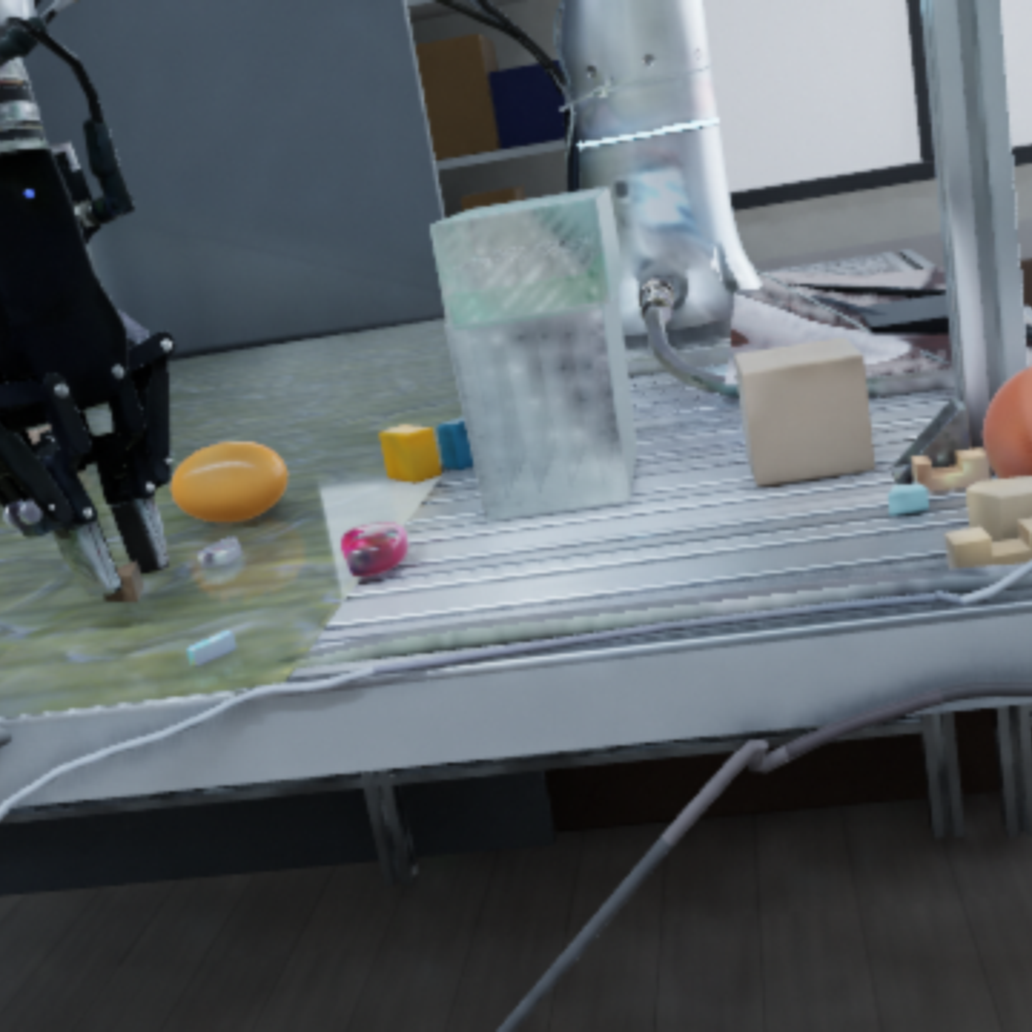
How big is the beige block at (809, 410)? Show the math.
True size ~ 6.3 cm
Endpoints: (742, 420), (868, 402)
Size in pixels = sqrt((868 - 742)**2 + (420 - 402)**2) = 127 px
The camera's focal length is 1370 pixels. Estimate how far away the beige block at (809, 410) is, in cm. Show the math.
Distance = focal length * true size / size in pixels = 1370 * 6.3 / 127 = 68.0 cm
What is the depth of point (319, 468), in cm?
93.4
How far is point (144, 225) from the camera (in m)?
1.74
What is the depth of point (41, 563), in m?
0.80
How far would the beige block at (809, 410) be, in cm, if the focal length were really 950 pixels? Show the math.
Distance = focal length * true size / size in pixels = 950 * 6.3 / 127 = 47.1 cm
